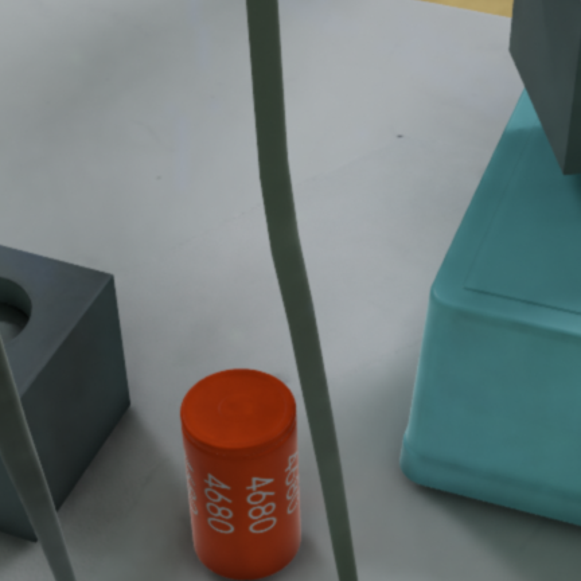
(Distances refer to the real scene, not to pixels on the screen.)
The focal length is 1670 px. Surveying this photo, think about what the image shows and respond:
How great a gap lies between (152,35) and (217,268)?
22.3cm

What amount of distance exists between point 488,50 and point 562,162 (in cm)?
32.3

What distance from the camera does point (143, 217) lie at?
2.887 ft

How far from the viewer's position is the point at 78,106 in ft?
3.14

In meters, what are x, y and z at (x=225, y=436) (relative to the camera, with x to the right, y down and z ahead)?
(-0.025, 0.057, 0.648)

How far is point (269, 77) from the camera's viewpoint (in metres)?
0.42

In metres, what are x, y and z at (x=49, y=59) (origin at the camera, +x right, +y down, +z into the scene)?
(-0.144, -0.137, 0.996)

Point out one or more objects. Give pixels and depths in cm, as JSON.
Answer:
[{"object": "orange cylinder", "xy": [257, 479], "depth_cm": 65.5}]

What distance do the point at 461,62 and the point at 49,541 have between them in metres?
0.48

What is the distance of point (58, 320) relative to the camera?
27.59 inches

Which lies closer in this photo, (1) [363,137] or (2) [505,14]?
(1) [363,137]

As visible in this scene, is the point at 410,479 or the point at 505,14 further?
the point at 505,14

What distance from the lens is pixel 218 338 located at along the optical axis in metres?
0.81

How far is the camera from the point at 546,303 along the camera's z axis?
66.7 cm

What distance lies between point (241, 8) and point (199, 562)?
1.439ft

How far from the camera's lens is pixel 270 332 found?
810 millimetres

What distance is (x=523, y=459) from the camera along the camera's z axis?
2.301 ft

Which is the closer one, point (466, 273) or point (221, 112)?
point (466, 273)
